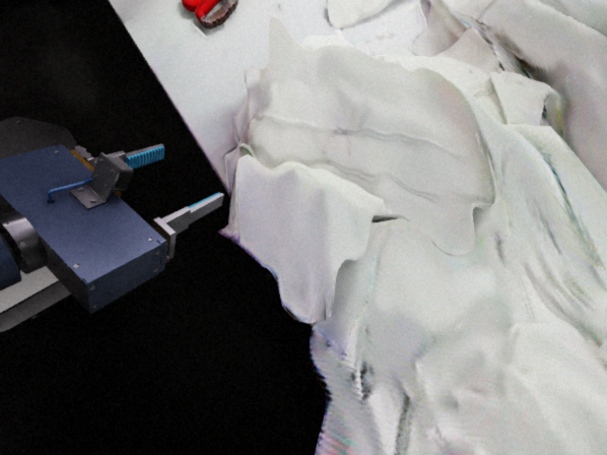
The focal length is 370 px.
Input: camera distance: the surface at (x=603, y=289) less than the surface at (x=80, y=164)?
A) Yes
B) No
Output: B) No
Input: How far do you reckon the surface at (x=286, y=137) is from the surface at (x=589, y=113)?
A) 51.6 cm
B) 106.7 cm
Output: A) 51.6 cm
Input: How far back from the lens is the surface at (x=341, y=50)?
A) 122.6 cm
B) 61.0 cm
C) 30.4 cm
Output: B) 61.0 cm
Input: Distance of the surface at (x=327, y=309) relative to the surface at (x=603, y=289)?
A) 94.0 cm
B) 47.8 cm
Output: B) 47.8 cm
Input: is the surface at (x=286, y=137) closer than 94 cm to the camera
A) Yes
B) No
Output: A) Yes
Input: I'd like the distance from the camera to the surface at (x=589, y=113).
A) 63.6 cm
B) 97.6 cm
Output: A) 63.6 cm
